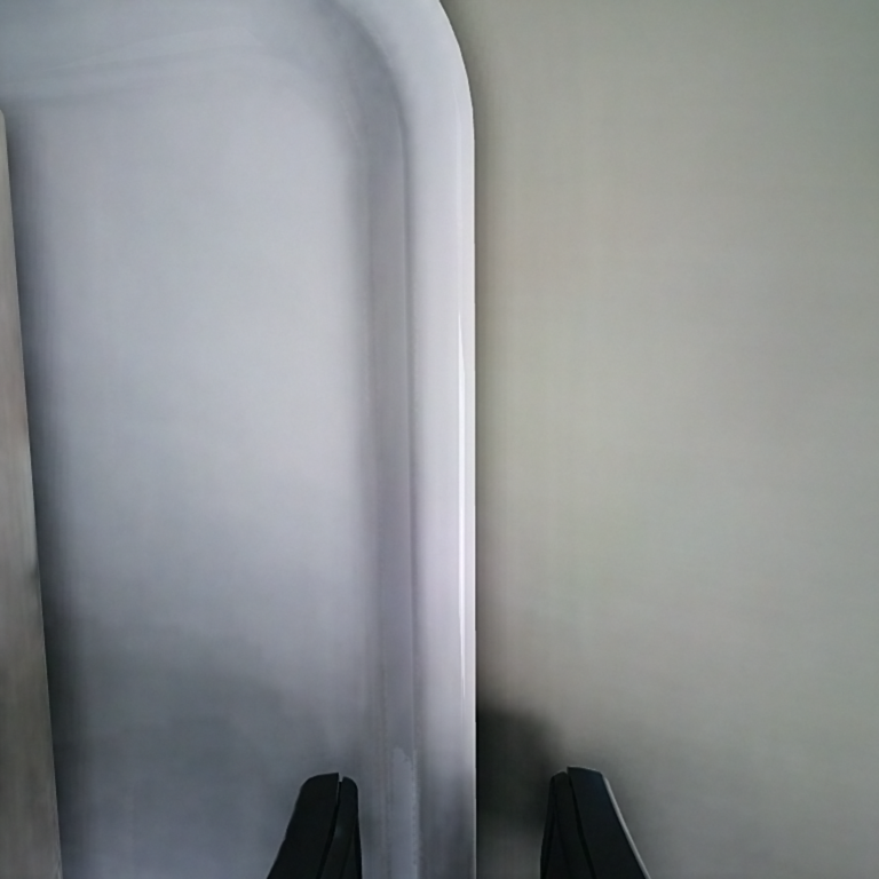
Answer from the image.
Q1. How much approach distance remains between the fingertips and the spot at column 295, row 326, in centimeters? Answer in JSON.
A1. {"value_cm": 3.9}

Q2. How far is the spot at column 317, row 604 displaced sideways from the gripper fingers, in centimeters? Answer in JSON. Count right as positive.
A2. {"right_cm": -2.1}

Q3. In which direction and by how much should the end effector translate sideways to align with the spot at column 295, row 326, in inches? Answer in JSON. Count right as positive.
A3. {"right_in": -0.9}

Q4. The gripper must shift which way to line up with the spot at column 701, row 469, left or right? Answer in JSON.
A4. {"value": "right"}

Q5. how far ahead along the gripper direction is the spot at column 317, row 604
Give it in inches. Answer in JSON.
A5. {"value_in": 1.0}

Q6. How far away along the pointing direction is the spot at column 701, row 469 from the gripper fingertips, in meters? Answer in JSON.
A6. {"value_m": 0.021}

